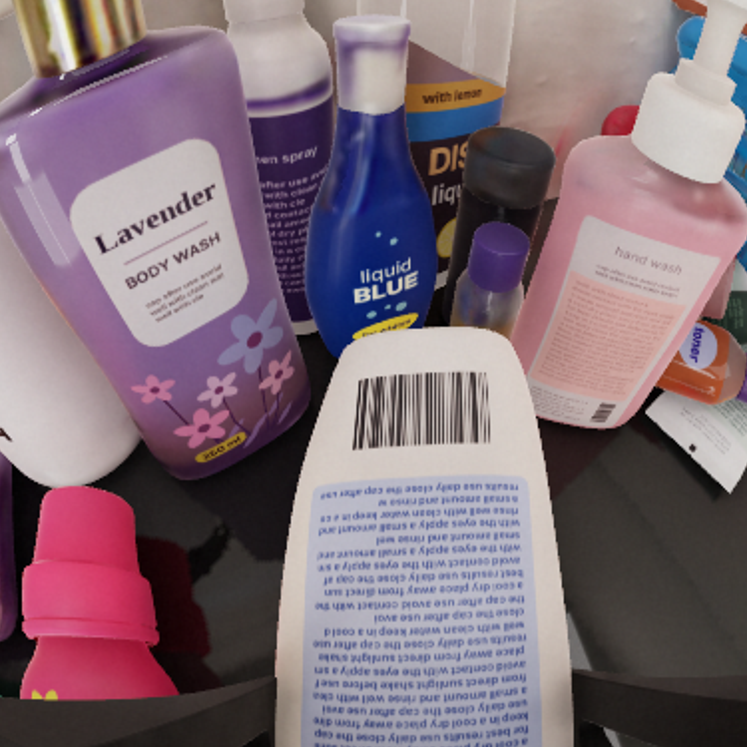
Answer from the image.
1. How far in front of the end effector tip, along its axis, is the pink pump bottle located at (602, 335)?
5.6cm
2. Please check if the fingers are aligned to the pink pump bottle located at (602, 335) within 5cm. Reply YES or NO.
NO
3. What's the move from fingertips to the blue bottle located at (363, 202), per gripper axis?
left: 1.7cm, up: 13.8cm and forward: 5.0cm
